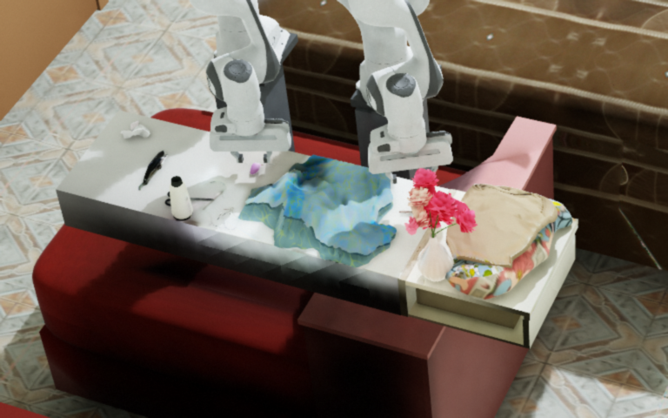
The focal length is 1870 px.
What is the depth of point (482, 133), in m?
5.271
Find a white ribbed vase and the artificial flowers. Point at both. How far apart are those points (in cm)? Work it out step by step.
White ribbed vase: pixel (437, 260), depth ~ 428.1 cm
Artificial flowers: pixel (426, 195), depth ~ 423.9 cm
Difference in the image plane ~ 15.1 cm
Depth difference = 428.1 - 423.9 = 4.2 cm
Distance = sqrt(difference in the image plane**2 + depth difference**2) = sqrt(15.1**2 + 4.2**2) = 15.7 cm
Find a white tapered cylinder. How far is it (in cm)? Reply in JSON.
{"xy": [178, 209], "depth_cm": 453.8}
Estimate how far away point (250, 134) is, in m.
4.543
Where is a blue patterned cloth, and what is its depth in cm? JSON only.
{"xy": [346, 232], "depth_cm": 444.6}
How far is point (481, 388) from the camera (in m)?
5.035
